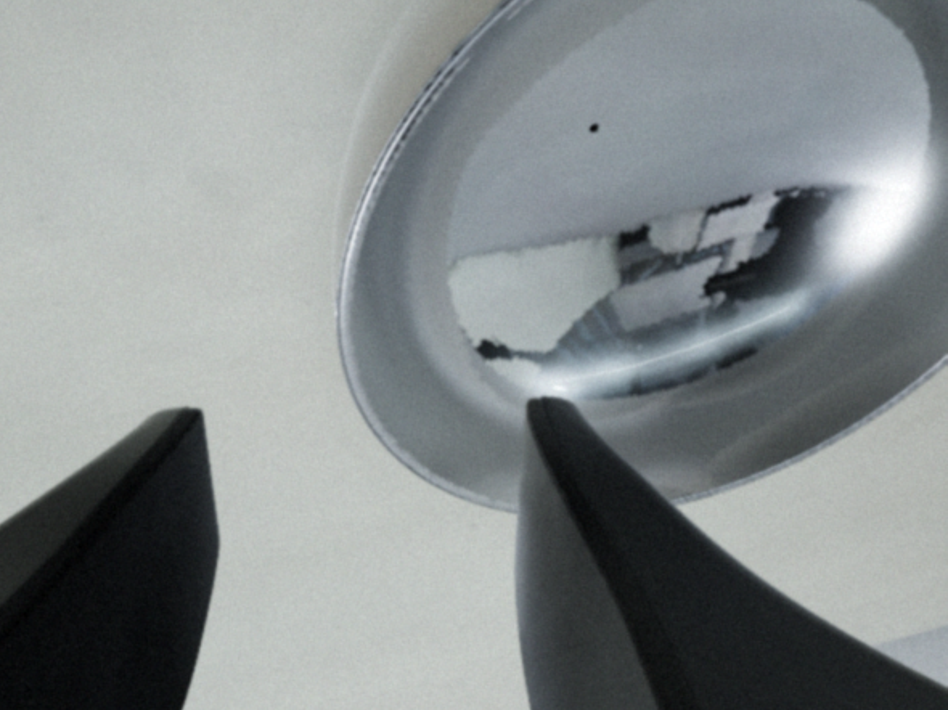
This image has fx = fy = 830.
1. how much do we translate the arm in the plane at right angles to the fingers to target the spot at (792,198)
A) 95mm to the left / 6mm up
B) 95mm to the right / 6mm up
B
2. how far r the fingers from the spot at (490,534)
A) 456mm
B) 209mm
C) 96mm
B
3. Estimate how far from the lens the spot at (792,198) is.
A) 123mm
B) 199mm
B
